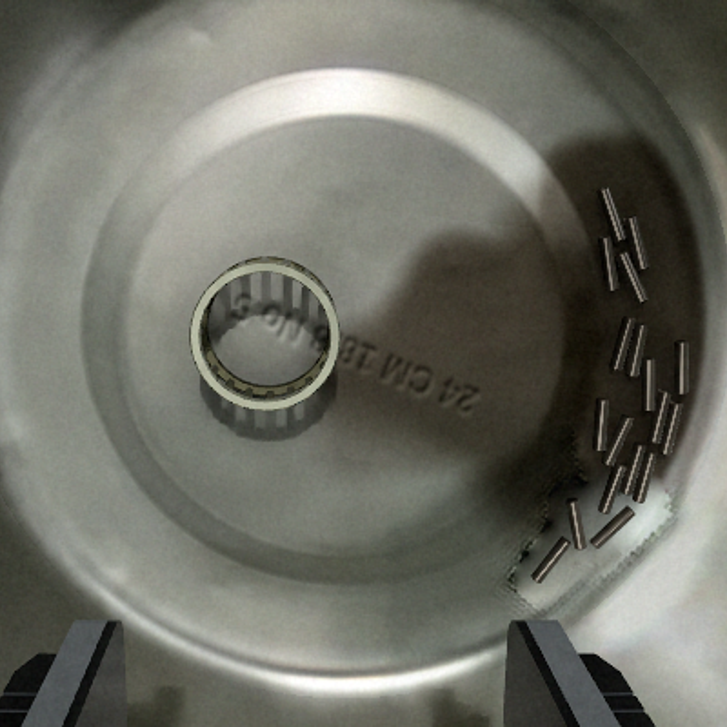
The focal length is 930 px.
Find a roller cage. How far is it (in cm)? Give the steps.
Pixel: (262, 262)
Endpoints: (264, 256), (264, 410)
Apparent size = 410 - 256 = 154 px
Physical size ≈ 3.4 cm
Depth = focal length * physical size / apparent size = 930 * 3.4 / 154 = 20.5 cm
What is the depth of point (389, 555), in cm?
23.3
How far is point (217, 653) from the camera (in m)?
0.241
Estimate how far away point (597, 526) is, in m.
0.235
